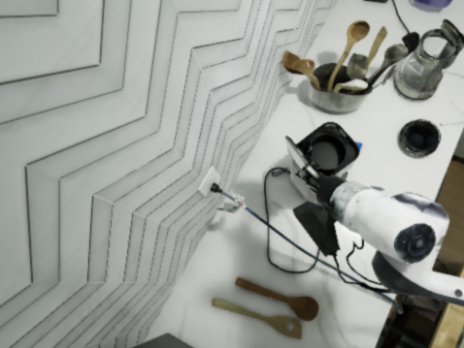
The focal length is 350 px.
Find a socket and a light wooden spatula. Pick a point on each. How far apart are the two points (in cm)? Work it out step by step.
Socket: at (213, 177), depth ≈ 100.2 cm
Light wooden spatula: at (278, 323), depth ≈ 109.1 cm
Offset across the image ≈ 49.8 cm
Depth offset = 109.1 - 100.2 = 8.9 cm
Total distance = sqrt(offset across the image^2 + depth offset^2) = sqrt(49.8^2 + 8.9^2) = 50.6 cm
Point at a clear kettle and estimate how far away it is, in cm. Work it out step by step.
Pixel: (421, 69)
Edges: (405, 96), (455, 26)
Size in the image = sqrt((455 - 405)^2 + (96 - 26)^2) = 86 px
Real size ≈ 29.8 cm
Depth = focal length * real size / size in the image = 350 * 29.8 / 86 = 121.3 cm
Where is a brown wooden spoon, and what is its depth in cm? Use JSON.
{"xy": [307, 305], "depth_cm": 109.3}
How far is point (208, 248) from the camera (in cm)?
119.3
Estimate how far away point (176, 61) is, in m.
0.590
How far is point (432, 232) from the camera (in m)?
0.543
